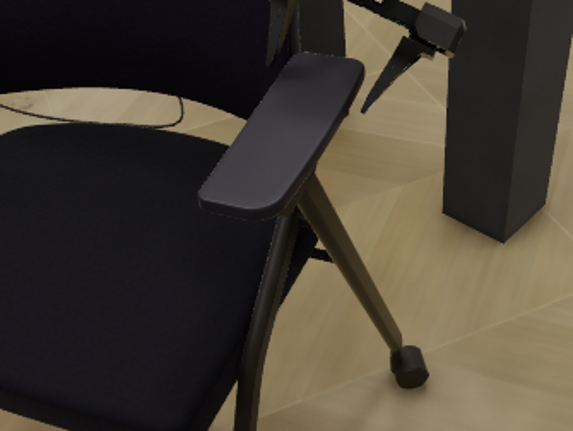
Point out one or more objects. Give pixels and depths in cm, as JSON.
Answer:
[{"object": "black chair", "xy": [118, 291], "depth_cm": 83.1}]

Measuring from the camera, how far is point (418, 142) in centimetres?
177.3

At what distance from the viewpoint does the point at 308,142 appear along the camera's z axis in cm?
66.5

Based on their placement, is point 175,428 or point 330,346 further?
point 330,346

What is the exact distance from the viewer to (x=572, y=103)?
1.825m

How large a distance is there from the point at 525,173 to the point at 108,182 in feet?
2.589

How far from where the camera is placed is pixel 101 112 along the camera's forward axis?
1982 mm

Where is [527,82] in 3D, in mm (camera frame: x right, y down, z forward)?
(377, -206, 1305)

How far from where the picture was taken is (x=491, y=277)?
1.457 meters

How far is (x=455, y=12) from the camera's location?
131.7 cm

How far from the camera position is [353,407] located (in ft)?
4.191

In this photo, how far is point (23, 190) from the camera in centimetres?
97.5

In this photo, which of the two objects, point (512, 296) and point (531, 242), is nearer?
point (512, 296)

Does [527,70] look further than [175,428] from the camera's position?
Yes

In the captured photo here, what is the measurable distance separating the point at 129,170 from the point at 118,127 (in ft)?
0.333

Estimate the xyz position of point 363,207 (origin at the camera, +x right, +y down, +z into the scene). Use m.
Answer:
(0.151, -0.014, 1.633)

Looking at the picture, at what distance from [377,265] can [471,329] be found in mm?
221

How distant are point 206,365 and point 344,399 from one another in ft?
1.916
